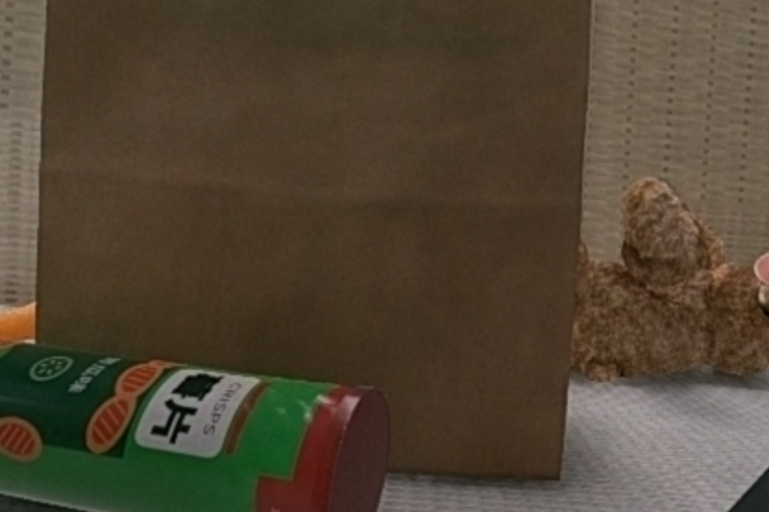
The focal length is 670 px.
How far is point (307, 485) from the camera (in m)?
0.242
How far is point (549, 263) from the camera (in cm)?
36.8
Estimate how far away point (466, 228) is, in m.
0.363
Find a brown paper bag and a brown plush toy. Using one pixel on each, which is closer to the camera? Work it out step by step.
Brown paper bag: at (424, 239), depth: about 36.0 cm
Brown plush toy: at (720, 309), depth: about 67.3 cm
Depths: 36.0 < 67.3
Answer: brown paper bag
